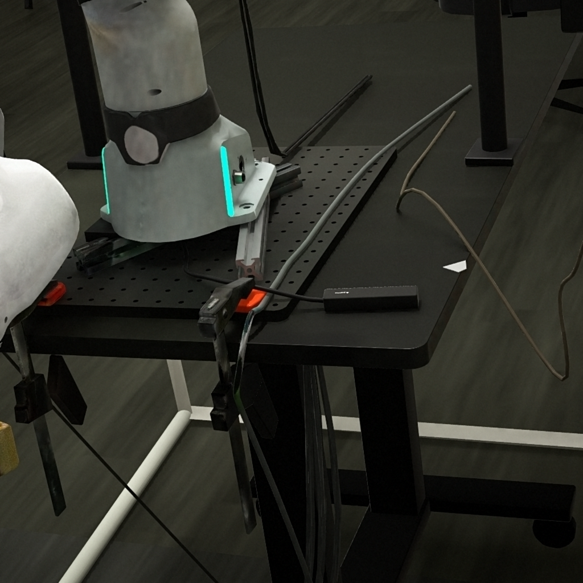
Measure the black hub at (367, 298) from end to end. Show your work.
Physical size ≈ 9.4 cm
Endpoints: (323, 300), (418, 297)
Size in the image = sqrt((418 - 323)^2 + (300 - 297)^2) = 95 px
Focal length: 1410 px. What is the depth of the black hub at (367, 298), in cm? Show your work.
Distance from the camera = focal length * physical size / size in the image = 1410 * 9.4 / 95 = 139.5 cm
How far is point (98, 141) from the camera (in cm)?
187.7
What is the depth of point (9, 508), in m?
2.796
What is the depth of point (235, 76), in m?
2.182
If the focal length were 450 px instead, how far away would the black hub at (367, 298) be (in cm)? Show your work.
Distance from the camera = focal length * physical size / size in the image = 450 * 9.4 / 95 = 44.5 cm
